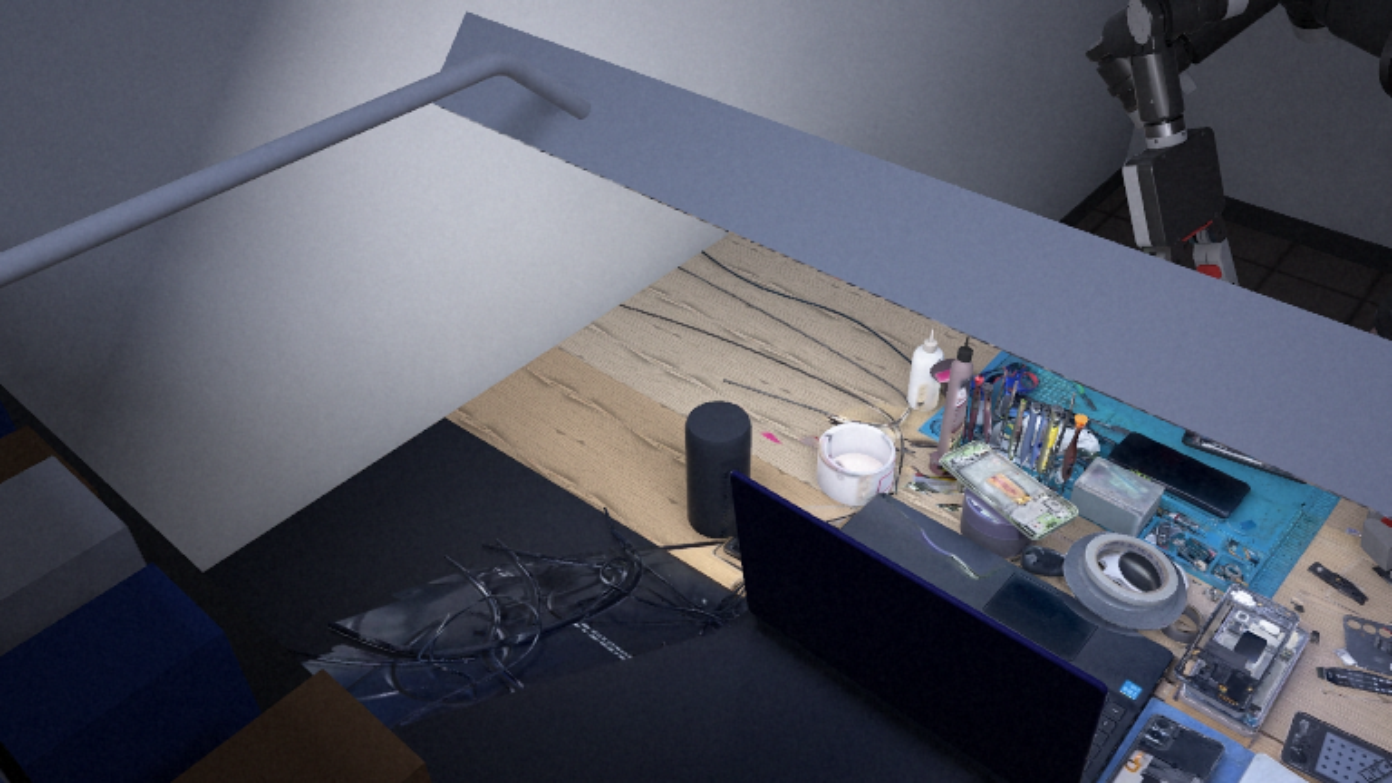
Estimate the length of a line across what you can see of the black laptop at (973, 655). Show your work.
Real size ≈ 44.7 cm
Edge pixels: (735, 523), (1122, 737)
Size in pixels = √((1122 − 735)² + (737 − 523)²) = 442 px
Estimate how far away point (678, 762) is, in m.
1.116
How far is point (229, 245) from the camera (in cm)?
118.5
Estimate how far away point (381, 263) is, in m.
1.356
